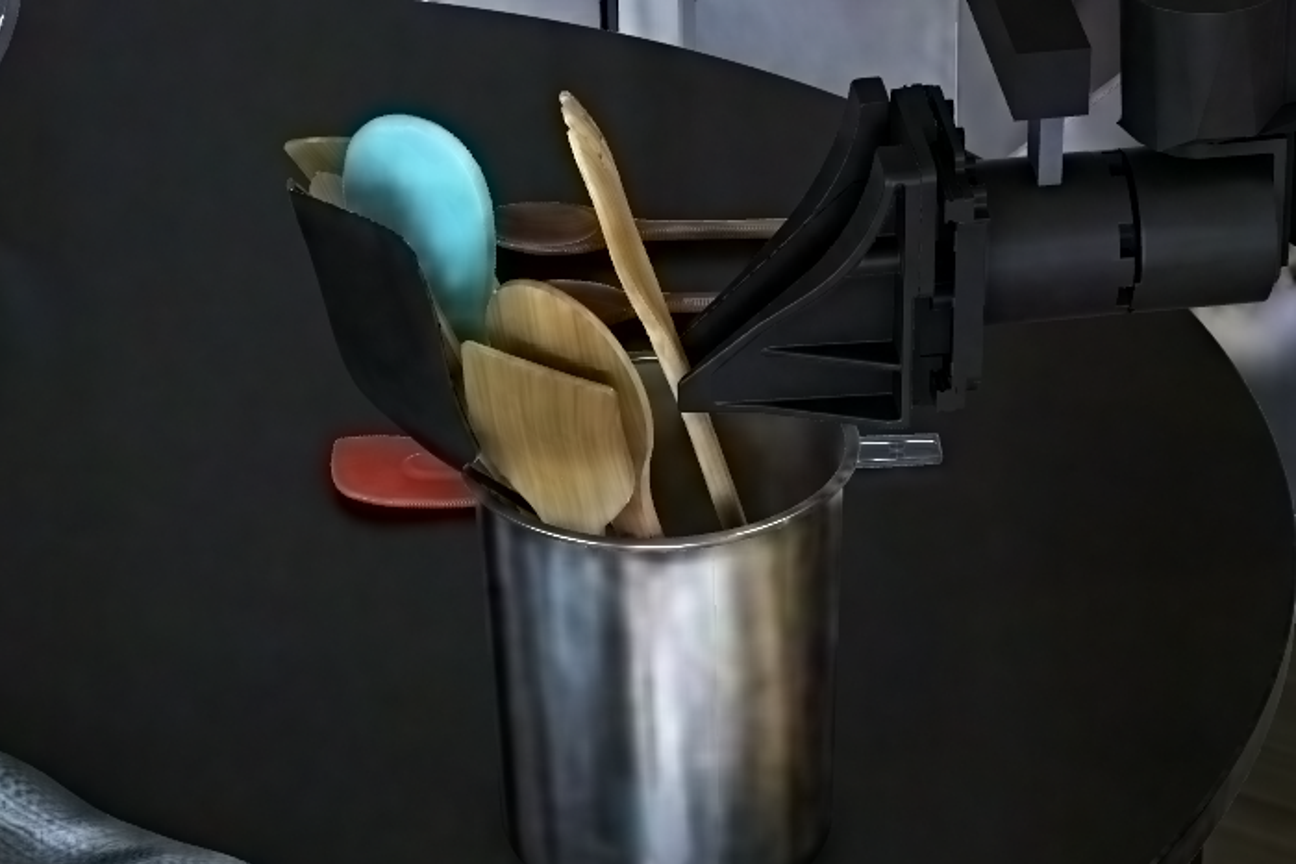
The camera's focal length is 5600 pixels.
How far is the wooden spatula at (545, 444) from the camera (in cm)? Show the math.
Real size: about 6.0 cm
Edge pixels: (470, 419), (634, 473)
Size in the image = sqrt((634 - 470)^2 + (473 - 419)^2) = 173 px
Depth = focal length * real size / size in the image = 5600 * 6.0 / 173 = 194.2 cm
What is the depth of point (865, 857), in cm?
206.2
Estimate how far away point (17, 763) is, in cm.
211.2
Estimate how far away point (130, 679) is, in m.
2.192
